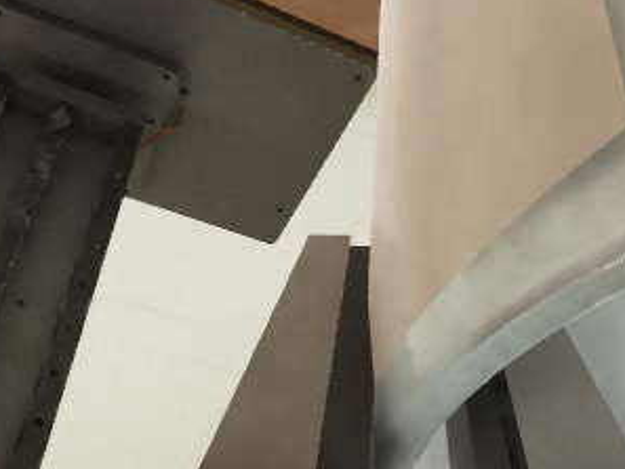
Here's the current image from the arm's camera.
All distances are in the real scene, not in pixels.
From point x=558, y=28 to point x=62, y=114 it is 76 centimetres.
Of the pair point x=327, y=3 and point x=558, y=28, the one farther out is point x=327, y=3.
Measured from the camera, point x=93, y=118 is 79 centimetres away.
